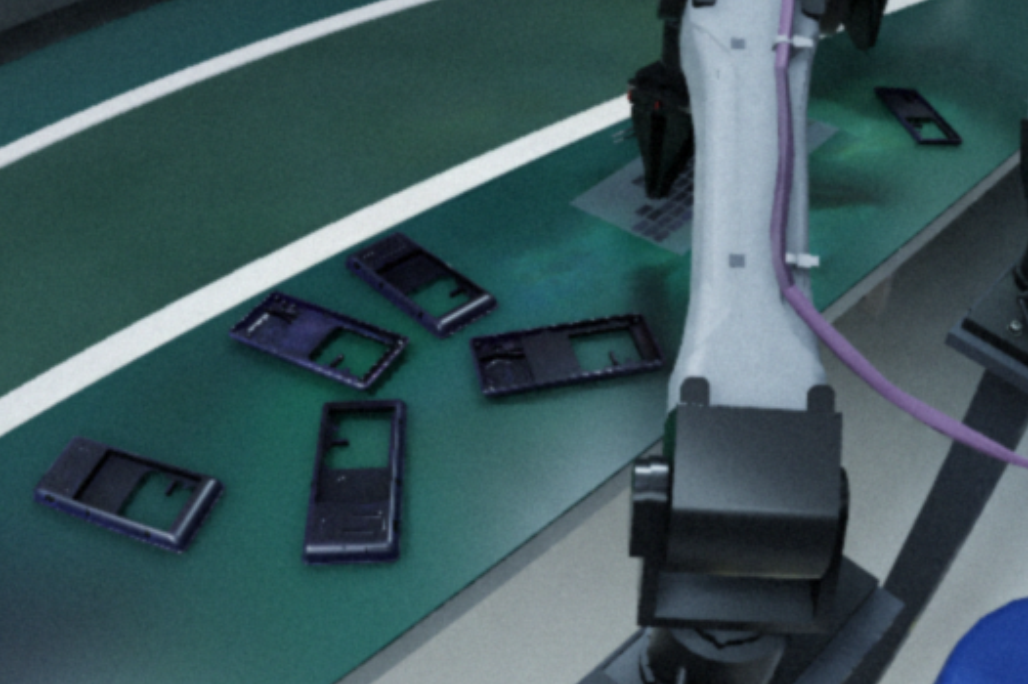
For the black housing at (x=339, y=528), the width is 2.2 in.
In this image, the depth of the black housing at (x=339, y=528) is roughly 19.2 in.
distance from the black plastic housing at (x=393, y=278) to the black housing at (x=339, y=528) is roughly 9.4 in
